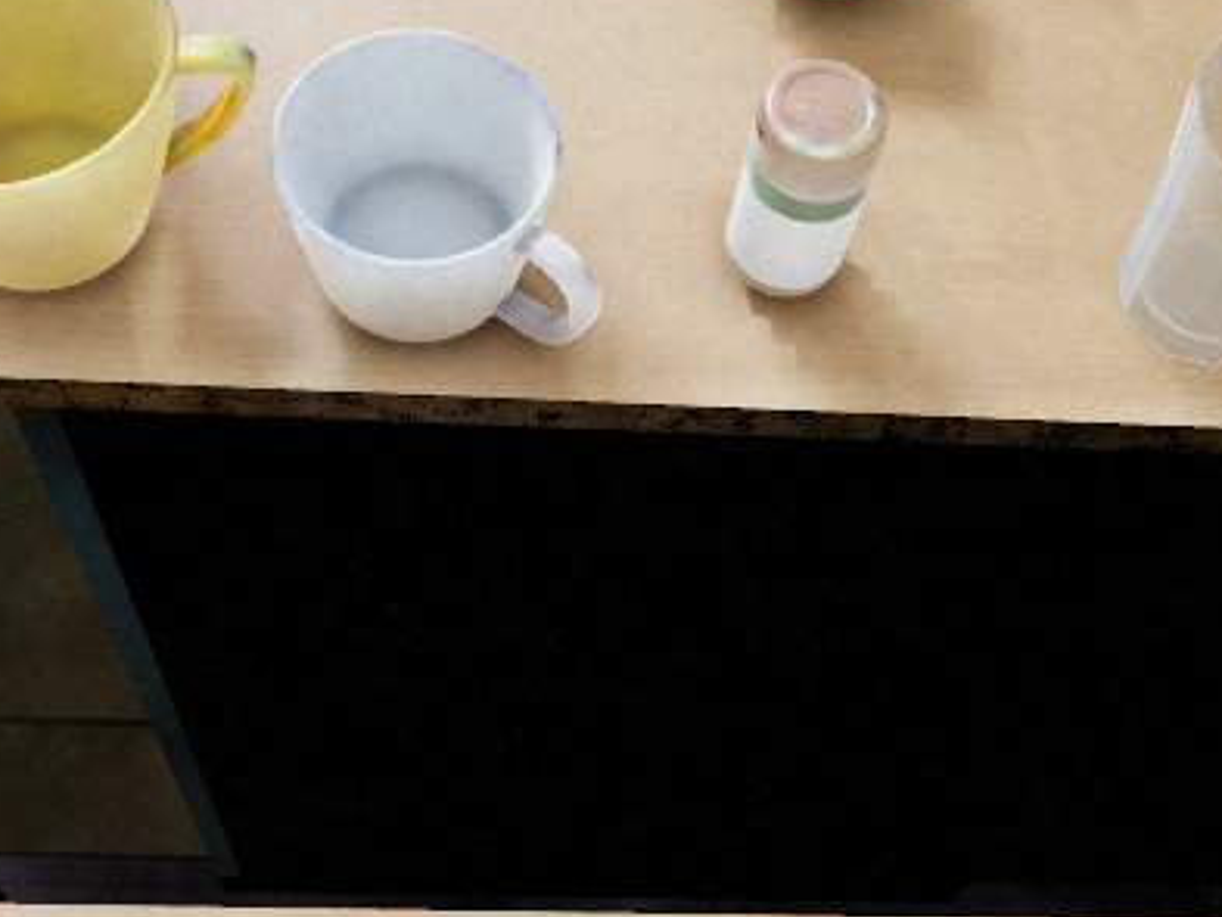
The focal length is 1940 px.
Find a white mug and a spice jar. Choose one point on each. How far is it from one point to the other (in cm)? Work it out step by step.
White mug: at (411, 163), depth ~ 79.4 cm
Spice jar: at (806, 169), depth ~ 70.3 cm
Difference in the image plane ~ 15.6 cm
Depth difference = 79.4 - 70.3 = 9.1 cm
Total distance = sqrt(difference in the image plane**2 + depth difference**2) = sqrt(15.6**2 + 9.1**2) = 18.1 cm
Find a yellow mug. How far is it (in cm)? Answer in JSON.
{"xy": [7, 97], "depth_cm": 77.3}
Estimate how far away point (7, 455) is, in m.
1.224
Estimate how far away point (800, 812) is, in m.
1.349
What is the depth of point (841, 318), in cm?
79.2
